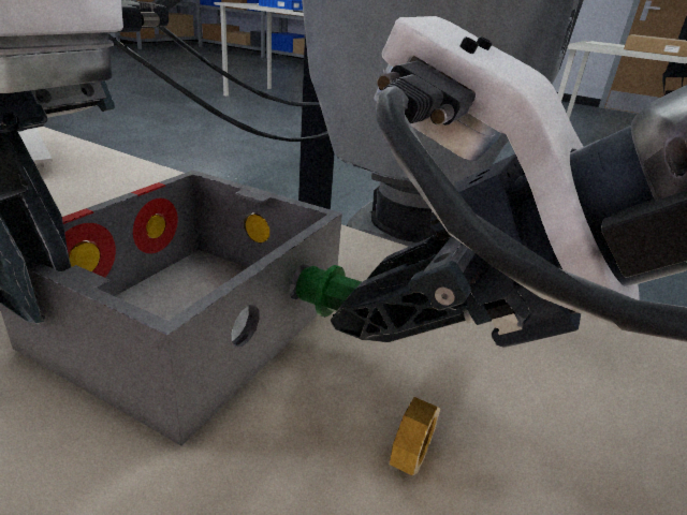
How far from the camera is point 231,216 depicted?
0.299m

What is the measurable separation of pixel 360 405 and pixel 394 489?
0.144ft

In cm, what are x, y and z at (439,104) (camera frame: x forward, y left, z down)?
(13.5, -2.7, -4.3)

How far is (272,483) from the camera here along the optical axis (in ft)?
0.601

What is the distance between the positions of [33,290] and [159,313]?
0.233 ft

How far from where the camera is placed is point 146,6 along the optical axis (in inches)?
6.83

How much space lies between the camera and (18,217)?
0.627ft

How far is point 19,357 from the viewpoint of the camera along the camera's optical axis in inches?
9.06

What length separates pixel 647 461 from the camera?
0.206m

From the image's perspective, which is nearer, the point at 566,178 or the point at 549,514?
the point at 566,178

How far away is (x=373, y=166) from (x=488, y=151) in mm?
94

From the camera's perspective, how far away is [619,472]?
7.88 inches

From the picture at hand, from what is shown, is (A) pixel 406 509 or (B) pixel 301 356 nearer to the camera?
(A) pixel 406 509

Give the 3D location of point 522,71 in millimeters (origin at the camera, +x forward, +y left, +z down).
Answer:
(161, -60, -62)

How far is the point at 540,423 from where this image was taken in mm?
220

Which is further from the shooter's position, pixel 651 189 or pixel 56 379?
pixel 56 379

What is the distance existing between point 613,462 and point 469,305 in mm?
103
